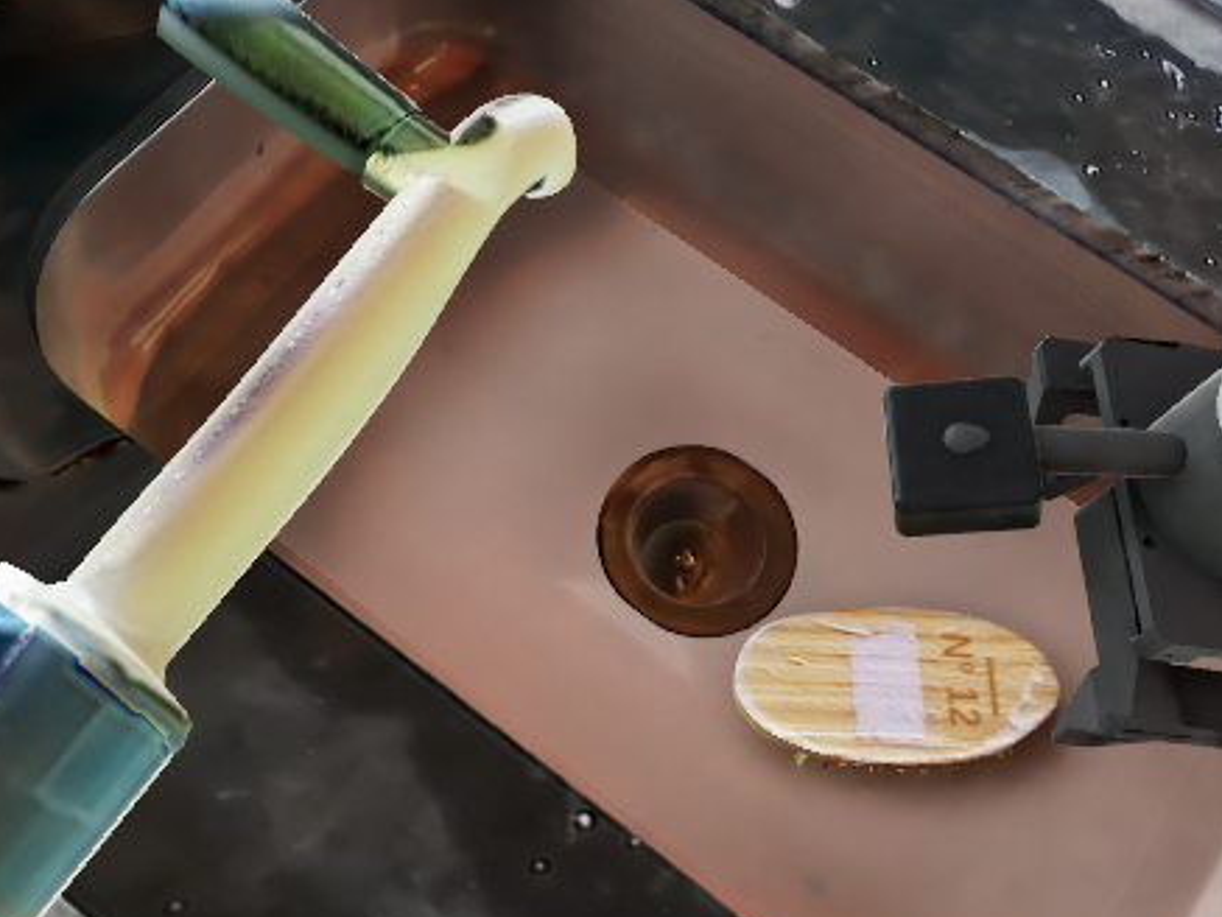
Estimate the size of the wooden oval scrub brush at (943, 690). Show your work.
Actual size ≈ 12.9 cm
Opposite edges: (732, 690), (1059, 690)
Size in pixels = 1059 − 732 = 327 px
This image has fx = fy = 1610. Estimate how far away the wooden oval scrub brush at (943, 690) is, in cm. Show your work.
Depth = focal length × actual size ÷ size in pixels = 1610 × 12.9 ÷ 327 = 63.5 cm
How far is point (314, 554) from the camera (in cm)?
66.6
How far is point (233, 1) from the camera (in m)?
0.31
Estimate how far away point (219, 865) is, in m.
0.48
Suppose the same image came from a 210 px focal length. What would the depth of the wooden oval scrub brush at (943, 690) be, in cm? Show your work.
Depth = focal length × actual size ÷ size in pixels = 210 × 12.9 ÷ 327 = 8.3 cm
